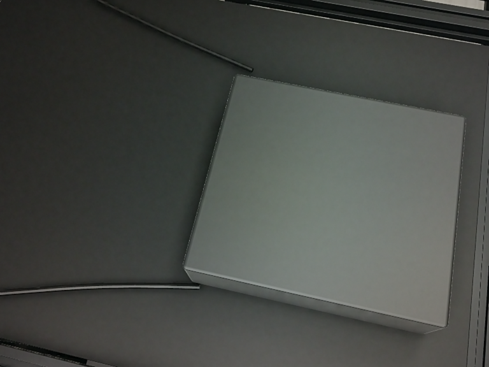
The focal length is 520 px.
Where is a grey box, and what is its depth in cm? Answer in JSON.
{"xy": [317, 234], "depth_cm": 52.0}
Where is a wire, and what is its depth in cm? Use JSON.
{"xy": [130, 285], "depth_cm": 56.9}
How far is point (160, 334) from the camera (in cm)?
55.6
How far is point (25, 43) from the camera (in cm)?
69.5
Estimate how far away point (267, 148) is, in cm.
55.5
